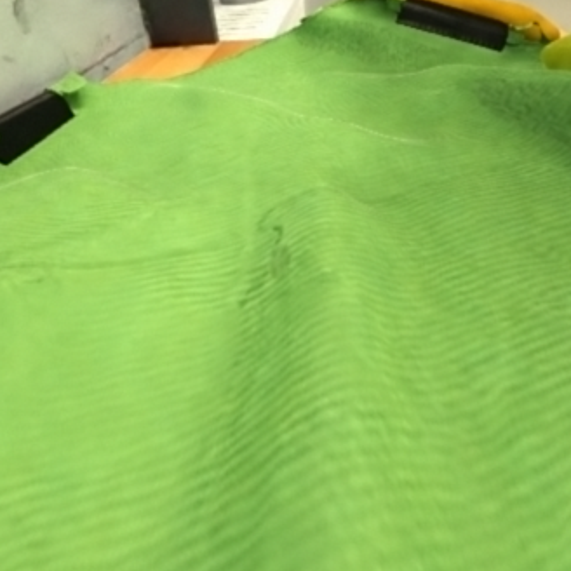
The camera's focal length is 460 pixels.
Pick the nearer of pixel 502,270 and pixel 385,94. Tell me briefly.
I'd say pixel 502,270.
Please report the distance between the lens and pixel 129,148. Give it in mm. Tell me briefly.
155mm from the camera.
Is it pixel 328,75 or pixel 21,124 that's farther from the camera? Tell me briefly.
Pixel 328,75, I'd say.
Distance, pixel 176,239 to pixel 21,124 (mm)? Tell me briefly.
About 97mm, straight-line.
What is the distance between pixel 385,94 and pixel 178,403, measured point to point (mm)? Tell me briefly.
Just about 142mm.
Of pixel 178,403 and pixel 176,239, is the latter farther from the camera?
yes
